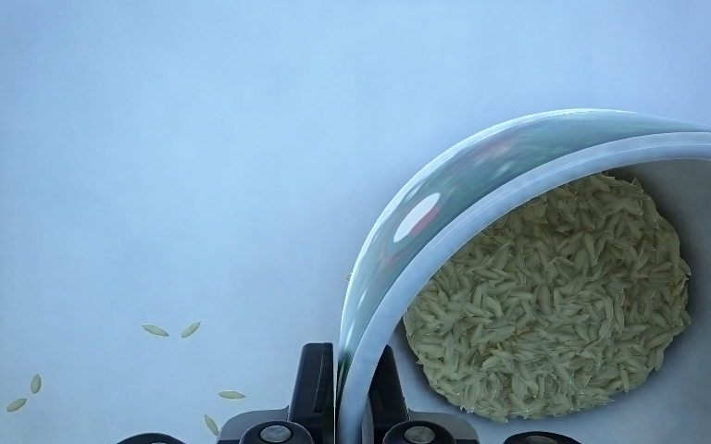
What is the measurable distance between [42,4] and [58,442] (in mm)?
150

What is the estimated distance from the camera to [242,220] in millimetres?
243

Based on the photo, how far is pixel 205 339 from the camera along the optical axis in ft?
0.830

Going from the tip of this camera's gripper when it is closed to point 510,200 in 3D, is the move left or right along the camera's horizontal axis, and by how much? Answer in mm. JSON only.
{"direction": "right", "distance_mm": 27}

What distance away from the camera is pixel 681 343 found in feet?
0.708

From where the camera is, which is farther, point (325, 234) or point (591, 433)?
point (325, 234)

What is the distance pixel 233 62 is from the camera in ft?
0.759

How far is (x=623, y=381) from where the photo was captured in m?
0.218

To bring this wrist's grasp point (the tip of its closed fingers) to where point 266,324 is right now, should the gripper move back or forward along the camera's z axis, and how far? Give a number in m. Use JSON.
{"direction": "forward", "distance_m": 0.086}

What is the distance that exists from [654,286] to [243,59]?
140 mm

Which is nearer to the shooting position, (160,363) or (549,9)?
(549,9)

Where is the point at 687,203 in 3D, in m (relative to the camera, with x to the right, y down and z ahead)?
(0.090, -0.005, 0.200)

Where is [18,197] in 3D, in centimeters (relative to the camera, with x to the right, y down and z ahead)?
(-11.1, -0.8, 24.2)

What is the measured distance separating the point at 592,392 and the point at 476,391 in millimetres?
35

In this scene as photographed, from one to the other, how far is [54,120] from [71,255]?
0.045 metres

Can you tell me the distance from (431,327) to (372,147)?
0.210 ft

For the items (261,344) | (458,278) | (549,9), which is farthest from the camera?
(261,344)

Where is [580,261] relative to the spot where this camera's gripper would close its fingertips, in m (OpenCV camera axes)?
(0.064, -0.025, 0.039)

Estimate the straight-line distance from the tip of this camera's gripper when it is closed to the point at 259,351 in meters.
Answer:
0.094

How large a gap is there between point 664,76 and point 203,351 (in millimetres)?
176

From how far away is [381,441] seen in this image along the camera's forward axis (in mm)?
129

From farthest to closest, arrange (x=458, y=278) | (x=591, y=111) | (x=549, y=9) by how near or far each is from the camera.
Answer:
1. (x=549, y=9)
2. (x=458, y=278)
3. (x=591, y=111)

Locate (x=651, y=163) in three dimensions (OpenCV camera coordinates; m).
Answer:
(0.078, -0.015, 0.194)

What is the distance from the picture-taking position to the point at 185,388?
0.257m

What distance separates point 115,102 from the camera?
23.5 centimetres

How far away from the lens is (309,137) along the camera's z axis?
237 mm
